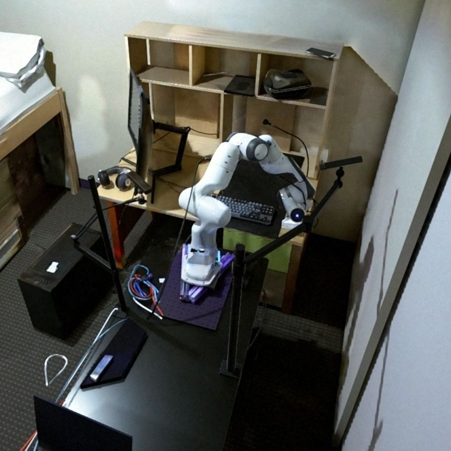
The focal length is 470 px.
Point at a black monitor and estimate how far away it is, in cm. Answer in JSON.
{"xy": [141, 117], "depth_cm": 238.8}
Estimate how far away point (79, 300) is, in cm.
286.3
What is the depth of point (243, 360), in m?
1.908
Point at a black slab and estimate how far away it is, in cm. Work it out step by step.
Pixel: (123, 340)
Opposite edges: (99, 384), (139, 326)
Apparent size = √((139 - 99)² + (384 - 326)²) = 70 px
Actual size ≈ 29.0 cm
Depth = focal length × actual size / apparent size = 470 × 29.0 / 70 = 194.7 cm
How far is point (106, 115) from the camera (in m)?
3.548
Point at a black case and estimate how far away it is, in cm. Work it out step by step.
Pixel: (296, 79)
Opposite edges: (263, 84), (311, 83)
Apparent size = √((311 - 263)² + (84 - 83)²) = 48 px
Actual size ≈ 26.3 cm
Depth = focal length × actual size / apparent size = 470 × 26.3 / 48 = 257.5 cm
